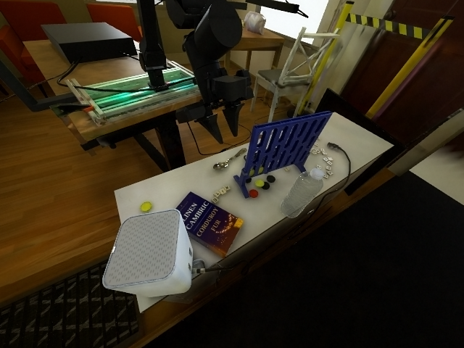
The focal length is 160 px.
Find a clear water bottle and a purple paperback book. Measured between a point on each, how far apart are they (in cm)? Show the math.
Clear water bottle: at (304, 184), depth ≈ 39.0 cm
Purple paperback book: at (194, 216), depth ≈ 45.6 cm
Gap across the image ≈ 29.9 cm
Depth gap = 45.6 - 39.0 = 6.6 cm
Straight-line distance = √(gap across the image² + depth gap²) = √(29.9² + 6.6²) = 30.6 cm
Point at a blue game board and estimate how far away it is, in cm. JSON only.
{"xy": [315, 123], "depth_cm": 46.6}
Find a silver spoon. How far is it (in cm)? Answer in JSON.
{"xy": [220, 165], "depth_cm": 62.2}
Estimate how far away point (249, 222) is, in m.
0.488
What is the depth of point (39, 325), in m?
0.753
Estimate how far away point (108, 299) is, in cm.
84.9
